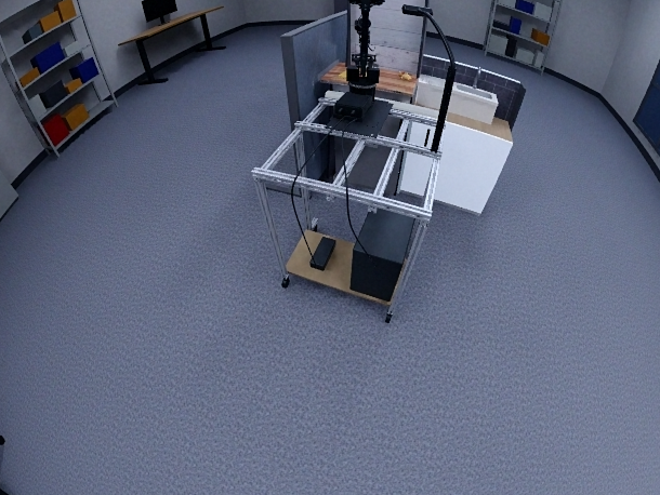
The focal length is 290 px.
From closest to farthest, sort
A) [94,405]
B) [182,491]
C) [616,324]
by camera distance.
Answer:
[182,491]
[94,405]
[616,324]

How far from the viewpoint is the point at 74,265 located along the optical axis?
1280 millimetres

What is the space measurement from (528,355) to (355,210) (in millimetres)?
1067

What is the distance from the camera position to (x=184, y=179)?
1655 millimetres

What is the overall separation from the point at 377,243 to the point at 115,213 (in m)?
1.665

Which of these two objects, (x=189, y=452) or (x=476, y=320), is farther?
(x=476, y=320)

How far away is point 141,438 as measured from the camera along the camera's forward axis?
793mm

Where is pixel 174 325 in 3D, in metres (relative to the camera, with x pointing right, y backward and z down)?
(-0.662, -1.091, 0.335)

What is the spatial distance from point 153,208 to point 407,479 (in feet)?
6.060

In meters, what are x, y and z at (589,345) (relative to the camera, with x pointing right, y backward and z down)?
(1.242, -0.946, 0.465)

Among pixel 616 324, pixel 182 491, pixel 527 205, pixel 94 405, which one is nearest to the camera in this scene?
pixel 182 491

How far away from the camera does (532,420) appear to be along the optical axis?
0.803 meters

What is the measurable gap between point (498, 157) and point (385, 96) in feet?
1.853

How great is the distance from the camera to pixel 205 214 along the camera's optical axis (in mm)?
1465

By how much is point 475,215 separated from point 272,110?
170.3cm

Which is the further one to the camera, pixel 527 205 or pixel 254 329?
pixel 527 205

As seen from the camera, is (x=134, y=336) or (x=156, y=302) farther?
(x=156, y=302)

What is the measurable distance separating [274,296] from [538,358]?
45.96 inches

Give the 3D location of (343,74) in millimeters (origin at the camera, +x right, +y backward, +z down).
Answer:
(61, -1117, -758)

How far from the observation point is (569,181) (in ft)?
5.366

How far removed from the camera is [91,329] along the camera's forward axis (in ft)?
3.462

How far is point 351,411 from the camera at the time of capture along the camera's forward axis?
0.901m

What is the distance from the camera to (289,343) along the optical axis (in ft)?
3.467
